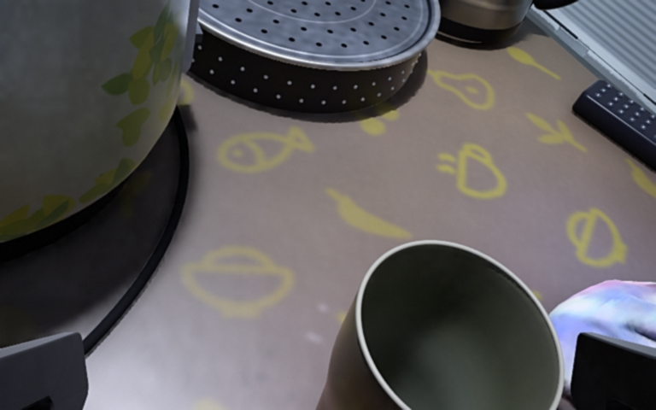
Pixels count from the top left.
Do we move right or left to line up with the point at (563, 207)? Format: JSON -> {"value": "right"}
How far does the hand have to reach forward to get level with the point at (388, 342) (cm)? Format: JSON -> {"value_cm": 13.2}
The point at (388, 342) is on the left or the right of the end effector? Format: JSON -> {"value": "right"}
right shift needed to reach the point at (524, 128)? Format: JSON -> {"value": true}
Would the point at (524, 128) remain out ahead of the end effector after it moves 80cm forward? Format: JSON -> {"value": false}
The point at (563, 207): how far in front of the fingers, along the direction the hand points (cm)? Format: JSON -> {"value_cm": 31.9}
